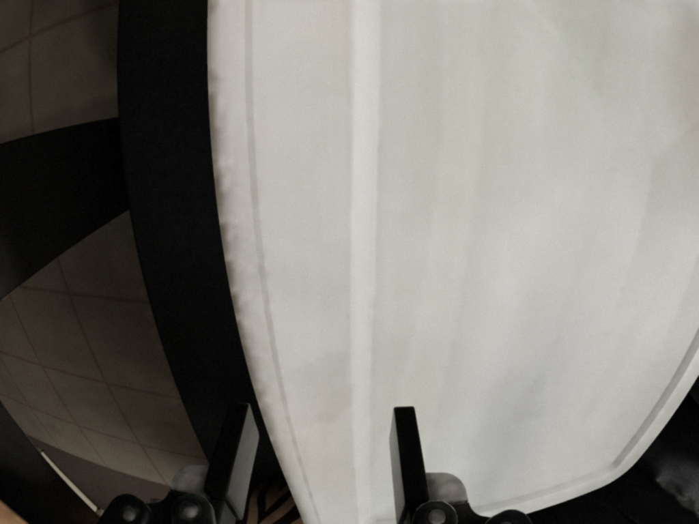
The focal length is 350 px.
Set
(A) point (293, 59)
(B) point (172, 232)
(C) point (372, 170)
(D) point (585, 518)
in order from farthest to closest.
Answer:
(D) point (585, 518), (B) point (172, 232), (C) point (372, 170), (A) point (293, 59)

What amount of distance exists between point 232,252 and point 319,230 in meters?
0.04

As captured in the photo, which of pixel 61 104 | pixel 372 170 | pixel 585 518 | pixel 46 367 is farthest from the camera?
pixel 46 367

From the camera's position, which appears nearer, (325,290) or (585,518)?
(325,290)

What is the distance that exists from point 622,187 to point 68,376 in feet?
5.45

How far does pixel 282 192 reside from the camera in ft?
0.41

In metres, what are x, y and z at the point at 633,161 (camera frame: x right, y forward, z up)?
(0.156, 0.142, 0.056)

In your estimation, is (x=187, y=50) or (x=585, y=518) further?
(x=585, y=518)

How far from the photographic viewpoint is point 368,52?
0.11 meters

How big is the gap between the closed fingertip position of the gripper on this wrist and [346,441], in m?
0.09

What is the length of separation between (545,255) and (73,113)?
39.39 inches

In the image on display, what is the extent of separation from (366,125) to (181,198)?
231mm

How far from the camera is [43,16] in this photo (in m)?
0.49

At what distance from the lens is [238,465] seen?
91mm

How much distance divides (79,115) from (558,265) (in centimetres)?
99.0

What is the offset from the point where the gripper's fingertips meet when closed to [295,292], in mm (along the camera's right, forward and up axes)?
(-12, 26, 44)

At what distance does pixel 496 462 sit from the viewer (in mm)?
247

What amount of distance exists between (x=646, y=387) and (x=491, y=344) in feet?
0.67

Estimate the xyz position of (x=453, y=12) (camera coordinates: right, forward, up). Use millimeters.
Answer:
(40, 107, 97)

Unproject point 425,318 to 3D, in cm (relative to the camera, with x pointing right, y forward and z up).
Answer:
(3.8, 16.7, -2.8)

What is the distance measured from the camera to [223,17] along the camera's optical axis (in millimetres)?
97

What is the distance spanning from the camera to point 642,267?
171 mm

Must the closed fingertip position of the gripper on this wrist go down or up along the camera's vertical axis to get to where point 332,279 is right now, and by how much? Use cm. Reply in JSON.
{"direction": "up", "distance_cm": 4.9}

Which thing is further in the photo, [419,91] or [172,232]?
[172,232]

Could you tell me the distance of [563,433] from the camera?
0.24 metres

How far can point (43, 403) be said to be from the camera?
1166 millimetres

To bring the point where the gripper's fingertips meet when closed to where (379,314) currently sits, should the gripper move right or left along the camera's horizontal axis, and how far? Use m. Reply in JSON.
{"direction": "right", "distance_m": 0.024}
